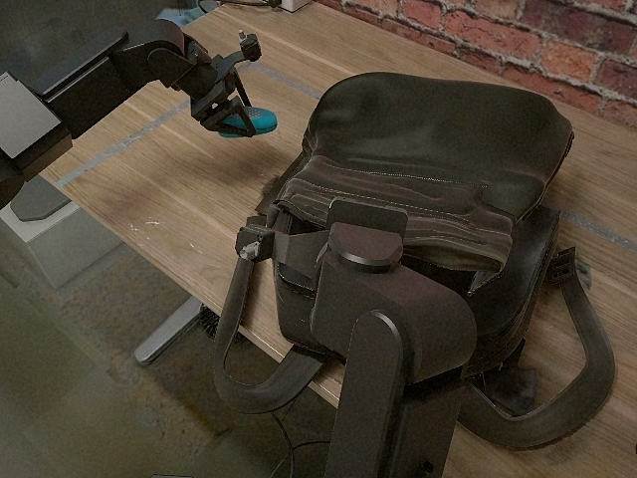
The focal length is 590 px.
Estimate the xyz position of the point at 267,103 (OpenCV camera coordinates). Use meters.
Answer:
(-0.098, -0.259, 1.115)

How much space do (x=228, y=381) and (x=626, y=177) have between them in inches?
28.30

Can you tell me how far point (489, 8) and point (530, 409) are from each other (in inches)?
28.84

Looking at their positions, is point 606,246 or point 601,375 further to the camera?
point 606,246

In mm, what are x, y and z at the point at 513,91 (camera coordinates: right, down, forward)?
(276, -210, 831)

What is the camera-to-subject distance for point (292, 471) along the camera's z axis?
3.803ft

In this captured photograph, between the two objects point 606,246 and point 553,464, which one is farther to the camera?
point 606,246

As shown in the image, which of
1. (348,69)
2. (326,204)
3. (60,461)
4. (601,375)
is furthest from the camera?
(60,461)

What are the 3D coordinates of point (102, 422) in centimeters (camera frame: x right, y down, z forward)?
(-60.0, 50.9, 162.1)

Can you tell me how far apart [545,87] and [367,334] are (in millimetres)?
914

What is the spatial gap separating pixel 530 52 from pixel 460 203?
52.3cm

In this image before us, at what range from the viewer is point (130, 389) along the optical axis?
168.2 centimetres

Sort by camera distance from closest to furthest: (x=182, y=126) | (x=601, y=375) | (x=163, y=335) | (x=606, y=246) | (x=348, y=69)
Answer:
(x=601, y=375)
(x=606, y=246)
(x=182, y=126)
(x=348, y=69)
(x=163, y=335)

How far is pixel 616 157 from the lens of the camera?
0.996 m

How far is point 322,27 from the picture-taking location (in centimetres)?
128.3

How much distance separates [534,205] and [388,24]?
2.189 ft

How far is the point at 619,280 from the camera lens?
834 mm

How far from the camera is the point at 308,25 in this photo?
1.289 metres

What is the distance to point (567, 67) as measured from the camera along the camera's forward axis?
105.4 centimetres

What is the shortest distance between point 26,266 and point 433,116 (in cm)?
166.3

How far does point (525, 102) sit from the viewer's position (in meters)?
0.832

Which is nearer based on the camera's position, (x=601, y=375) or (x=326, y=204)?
(x=326, y=204)

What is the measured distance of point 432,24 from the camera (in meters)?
1.178
